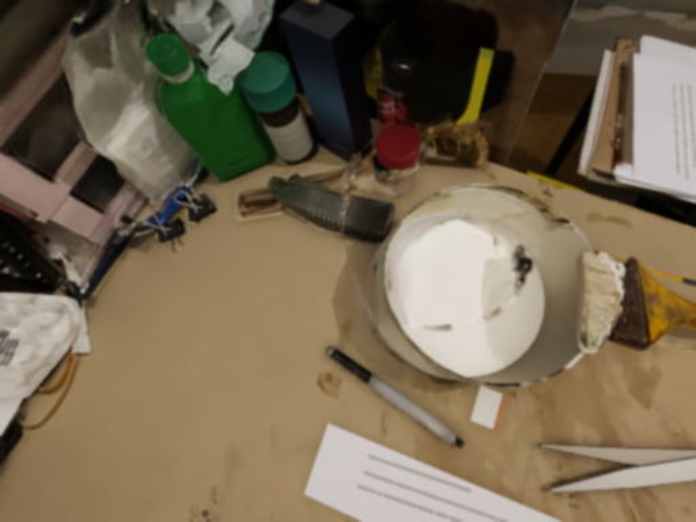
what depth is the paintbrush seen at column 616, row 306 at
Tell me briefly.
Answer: Approximately 249 mm.
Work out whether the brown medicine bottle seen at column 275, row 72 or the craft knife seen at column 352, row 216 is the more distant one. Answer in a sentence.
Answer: It would be the craft knife.
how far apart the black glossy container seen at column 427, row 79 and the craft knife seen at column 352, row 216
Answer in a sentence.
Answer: I'd say 134 mm.
